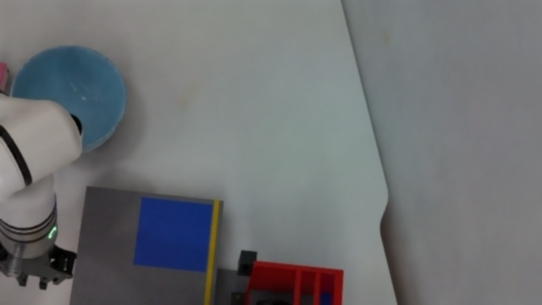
pixel column 337, row 139 depth from viewpoint:
1.72 m
pixel column 467, row 53 distance from viewpoint:
1.33 m
farther one between pixel column 150, row 12 and pixel column 517, row 219:
pixel column 150, row 12
direct distance pixel column 517, row 219–pixel column 337, row 139:
0.51 m
